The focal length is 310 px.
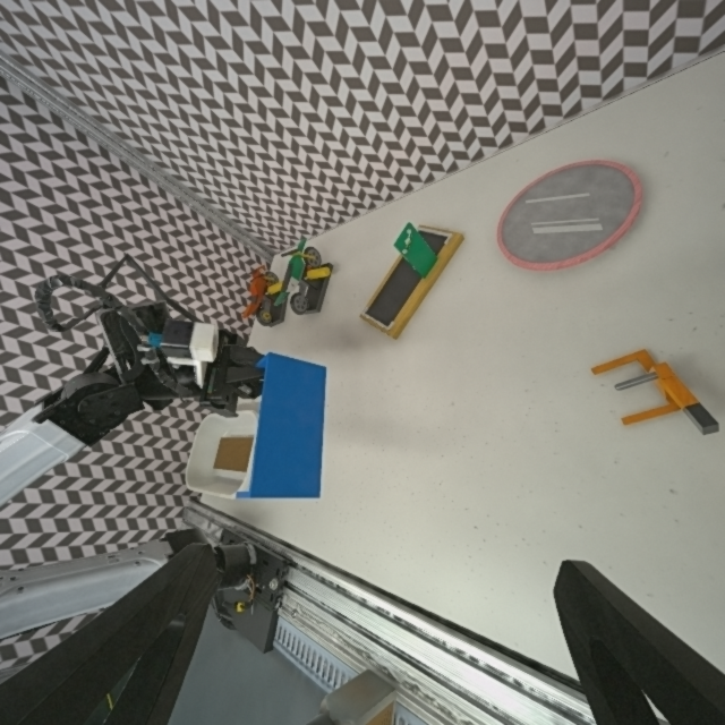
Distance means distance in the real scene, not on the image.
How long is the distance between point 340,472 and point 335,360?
212mm

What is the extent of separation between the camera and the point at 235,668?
522 mm

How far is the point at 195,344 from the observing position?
11.91 inches

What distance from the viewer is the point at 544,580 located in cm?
31.6

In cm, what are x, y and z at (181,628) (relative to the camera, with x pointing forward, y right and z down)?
(7.6, -4.4, 6.5)

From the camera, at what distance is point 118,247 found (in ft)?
2.308

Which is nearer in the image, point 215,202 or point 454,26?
point 454,26

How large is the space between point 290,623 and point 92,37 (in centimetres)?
99.5

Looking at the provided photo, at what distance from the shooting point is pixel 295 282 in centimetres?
67.7

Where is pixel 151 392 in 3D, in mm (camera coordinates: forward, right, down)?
(394, -265, 38)

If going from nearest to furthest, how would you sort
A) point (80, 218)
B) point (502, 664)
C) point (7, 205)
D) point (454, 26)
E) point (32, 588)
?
point (502, 664) → point (32, 588) → point (454, 26) → point (7, 205) → point (80, 218)

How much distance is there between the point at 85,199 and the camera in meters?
0.663

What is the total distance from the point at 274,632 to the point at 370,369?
44.4 centimetres

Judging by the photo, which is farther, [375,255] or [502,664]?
[375,255]

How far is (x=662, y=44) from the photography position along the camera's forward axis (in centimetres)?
41.1

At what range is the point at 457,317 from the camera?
483 mm

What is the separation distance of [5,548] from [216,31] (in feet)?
3.052
